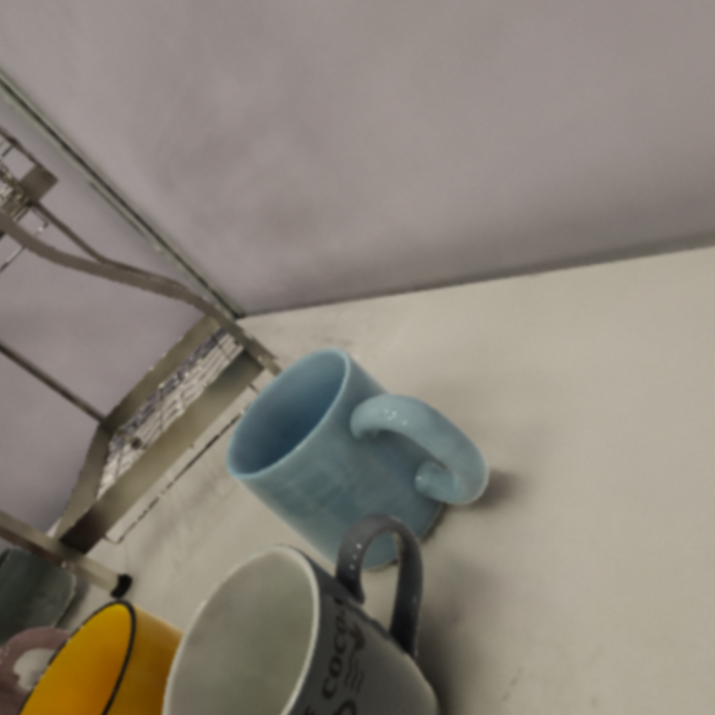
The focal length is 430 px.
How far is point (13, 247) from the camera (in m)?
0.780
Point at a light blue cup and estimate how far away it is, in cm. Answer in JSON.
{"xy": [370, 446], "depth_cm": 20.4}
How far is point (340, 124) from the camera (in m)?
0.369
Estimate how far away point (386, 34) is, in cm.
28.5
